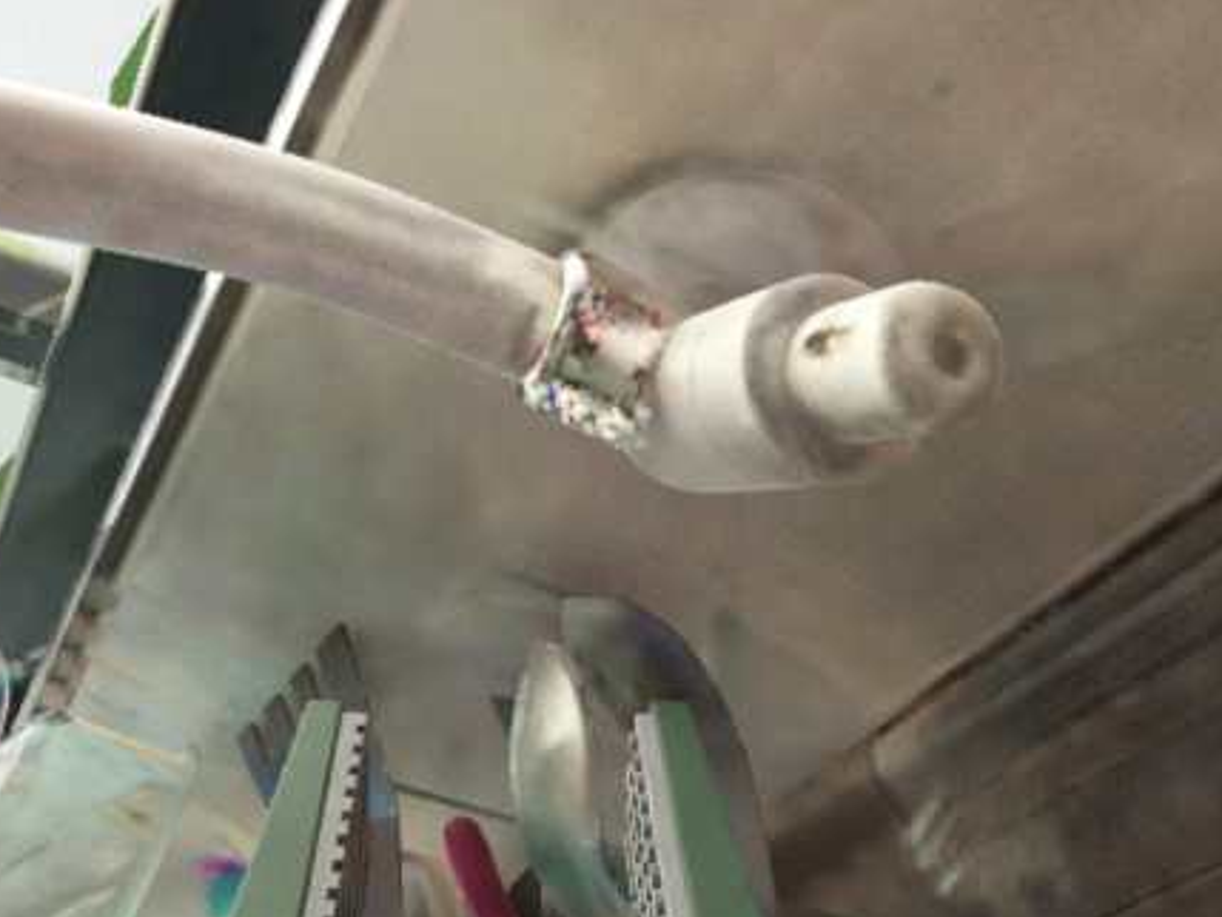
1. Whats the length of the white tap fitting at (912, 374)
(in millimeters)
26 millimetres
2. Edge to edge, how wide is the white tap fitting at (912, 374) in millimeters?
17 millimetres
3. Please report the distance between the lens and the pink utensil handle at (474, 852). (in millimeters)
309 millimetres
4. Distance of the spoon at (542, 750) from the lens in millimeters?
247 millimetres
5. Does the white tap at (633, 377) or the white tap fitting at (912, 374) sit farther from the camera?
The white tap
